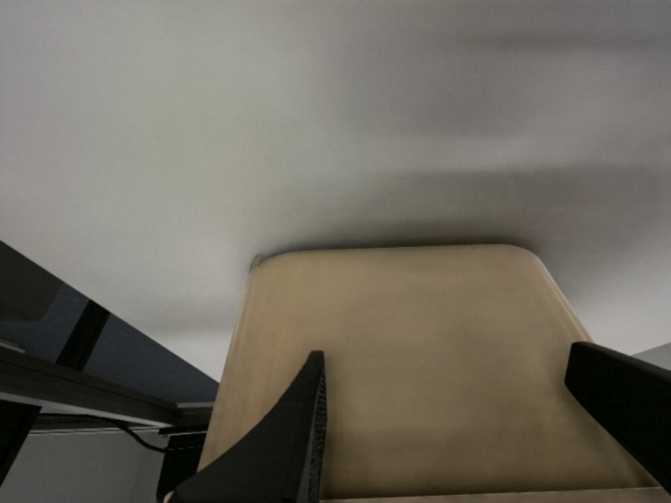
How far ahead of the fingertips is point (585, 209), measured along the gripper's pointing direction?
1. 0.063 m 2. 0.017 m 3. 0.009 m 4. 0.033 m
1.
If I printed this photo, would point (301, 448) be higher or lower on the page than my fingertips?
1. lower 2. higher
1.
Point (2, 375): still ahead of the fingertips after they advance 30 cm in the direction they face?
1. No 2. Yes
1.
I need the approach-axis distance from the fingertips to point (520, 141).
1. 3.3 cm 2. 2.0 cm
1.
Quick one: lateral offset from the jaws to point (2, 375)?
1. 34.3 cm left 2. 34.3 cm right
1.
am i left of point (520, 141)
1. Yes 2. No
1.
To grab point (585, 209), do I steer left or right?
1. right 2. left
1.
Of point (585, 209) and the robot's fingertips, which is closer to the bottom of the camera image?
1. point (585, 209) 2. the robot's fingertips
2.
